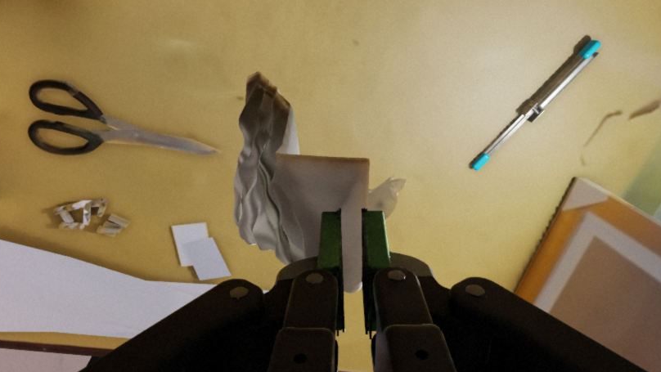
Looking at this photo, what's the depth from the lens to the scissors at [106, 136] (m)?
0.421m
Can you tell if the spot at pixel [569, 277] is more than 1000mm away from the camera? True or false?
False
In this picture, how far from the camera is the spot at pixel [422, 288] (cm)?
11.0cm
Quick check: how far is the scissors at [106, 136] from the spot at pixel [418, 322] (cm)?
41.6cm
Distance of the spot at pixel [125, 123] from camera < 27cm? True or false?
False
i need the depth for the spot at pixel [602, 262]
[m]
0.455m
